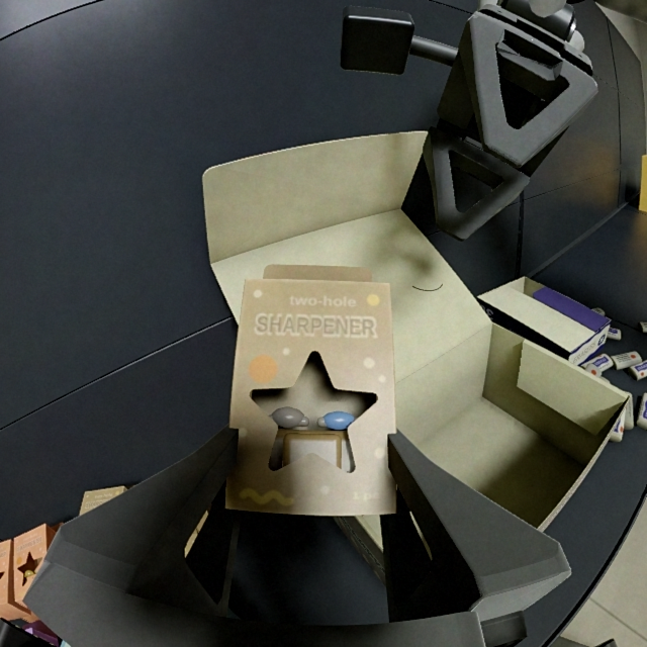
**Question:** Estimate how far from the lens the tan small box @ 297,418 is. (in mm) Use a full sentence.
**Answer:** The estimated depth of the tan small box @ 297,418 from the camera is 101 mm.

**Question:** Tell me the distance from the viewpoint to point 107,173. (in mm) Use a full sentence.
**Answer:** The camera is separated from point 107,173 by 196 mm.

**Question:** Please compute the straight-line distance between the tan small box @ 297,418 and point 171,141. (in mm) Use a full sentence.
**Answer:** The 3D distance between the tan small box @ 297,418 and point 171,141 comes to 229 mm.

**Question:** How far does point 74,44 lie from the point of view of this shot? (in mm) Use a full sentence.
**Answer:** From where the picture was taken, point 74,44 is about 135 mm away.

**Question:** Of the two, point 330,43 and point 535,140, which one is farther back? Use a full sentence.
**Answer:** Of point 330,43 and point 535,140, the one sitting further away is point 330,43.

**Question:** Tell which is farther away: point 594,192 or point 171,141. Use a full sentence.
**Answer:** Looking at point 594,192 and point 171,141, the one further back is point 594,192.

**Question:** Does the gap between the lens and point 256,618 exceed 420 mm? Answer yes or no.
**Answer:** No

